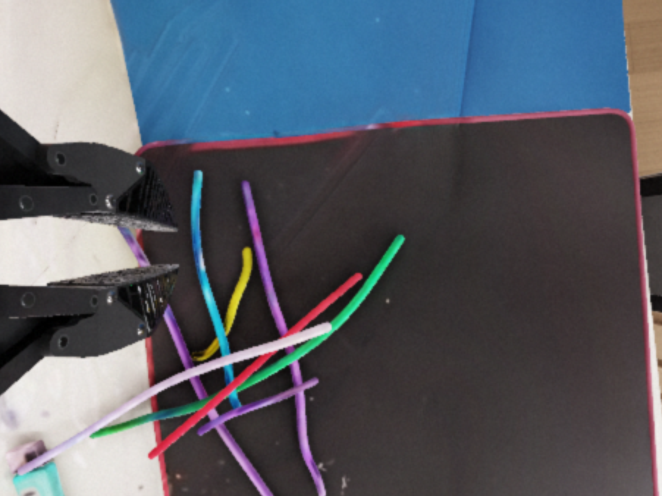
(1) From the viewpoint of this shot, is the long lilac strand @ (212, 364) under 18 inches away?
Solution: yes
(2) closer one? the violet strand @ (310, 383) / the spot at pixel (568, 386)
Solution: the violet strand @ (310, 383)
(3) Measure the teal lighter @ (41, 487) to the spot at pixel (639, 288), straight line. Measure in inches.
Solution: approximately 19.3 inches
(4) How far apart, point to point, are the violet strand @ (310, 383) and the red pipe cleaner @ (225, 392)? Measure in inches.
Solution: approximately 2.4 inches
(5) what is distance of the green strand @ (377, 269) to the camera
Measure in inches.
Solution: approximately 10.2 inches
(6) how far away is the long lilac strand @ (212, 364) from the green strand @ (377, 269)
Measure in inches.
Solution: approximately 5.4 inches
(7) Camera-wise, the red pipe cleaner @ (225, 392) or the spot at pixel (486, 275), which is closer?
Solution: the red pipe cleaner @ (225, 392)
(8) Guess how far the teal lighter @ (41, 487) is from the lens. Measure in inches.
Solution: approximately 9.6 inches
